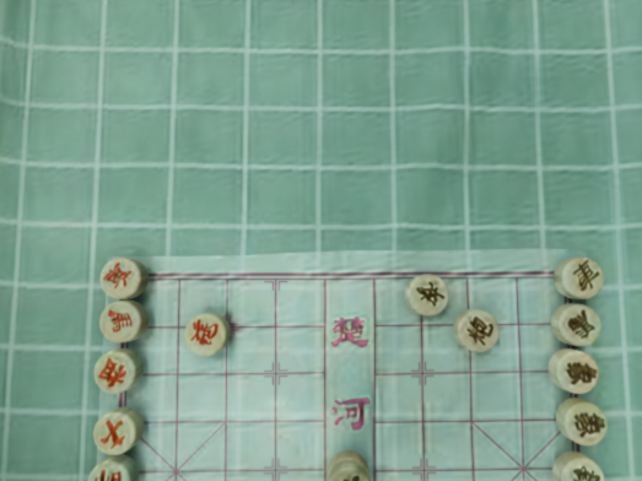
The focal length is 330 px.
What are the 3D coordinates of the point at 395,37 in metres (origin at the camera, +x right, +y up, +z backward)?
(0.051, 0.134, -0.228)

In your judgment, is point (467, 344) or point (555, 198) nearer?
point (467, 344)

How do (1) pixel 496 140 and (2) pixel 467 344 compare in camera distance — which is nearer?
(2) pixel 467 344

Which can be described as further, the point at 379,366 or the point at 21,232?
the point at 21,232

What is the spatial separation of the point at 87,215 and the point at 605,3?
371 mm

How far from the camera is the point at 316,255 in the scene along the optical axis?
0.21 m

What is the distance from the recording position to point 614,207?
204 mm

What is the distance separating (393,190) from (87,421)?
240 millimetres

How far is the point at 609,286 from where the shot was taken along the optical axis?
196mm

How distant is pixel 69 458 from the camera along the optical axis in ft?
0.64

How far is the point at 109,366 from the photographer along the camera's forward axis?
0.19 m

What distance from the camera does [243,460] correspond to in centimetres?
19.0

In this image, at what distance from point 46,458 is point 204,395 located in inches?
4.10

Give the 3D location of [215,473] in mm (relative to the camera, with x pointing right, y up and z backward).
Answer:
(-64, -143, -190)

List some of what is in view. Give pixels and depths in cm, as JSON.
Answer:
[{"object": "xiangqi horse", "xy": [572, 318], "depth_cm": 18.3}, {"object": "xiangqi cannon", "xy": [212, 329], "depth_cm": 19.2}, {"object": "xiangqi elephant", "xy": [120, 363], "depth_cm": 19.1}, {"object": "xiangqi chariot", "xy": [578, 275], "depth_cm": 18.6}]

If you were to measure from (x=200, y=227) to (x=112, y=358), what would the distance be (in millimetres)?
93

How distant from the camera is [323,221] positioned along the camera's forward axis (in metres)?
0.21

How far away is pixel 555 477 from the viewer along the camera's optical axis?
17.5cm
